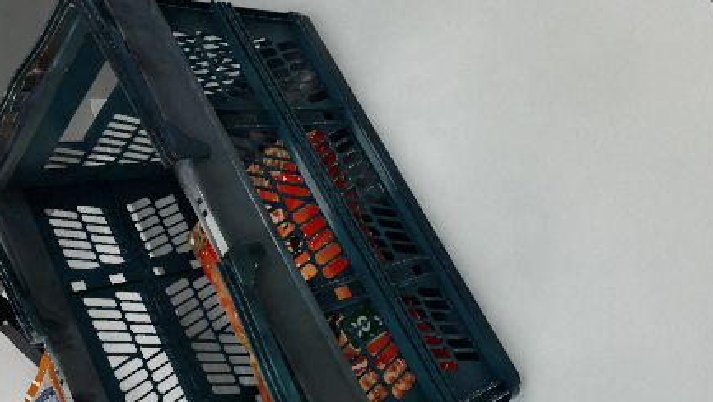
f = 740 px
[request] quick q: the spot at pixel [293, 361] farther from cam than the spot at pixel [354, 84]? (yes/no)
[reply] No.
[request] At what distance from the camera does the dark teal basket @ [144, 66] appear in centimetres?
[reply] Roughly 39.6 cm.
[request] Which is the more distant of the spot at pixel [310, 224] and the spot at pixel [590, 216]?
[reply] The spot at pixel [310, 224].
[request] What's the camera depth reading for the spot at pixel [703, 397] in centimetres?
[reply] Roughly 36.2 cm.
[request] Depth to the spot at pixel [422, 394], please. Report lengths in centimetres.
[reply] Roughly 38.5 cm.
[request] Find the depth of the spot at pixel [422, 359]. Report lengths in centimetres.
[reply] Roughly 39.1 cm.
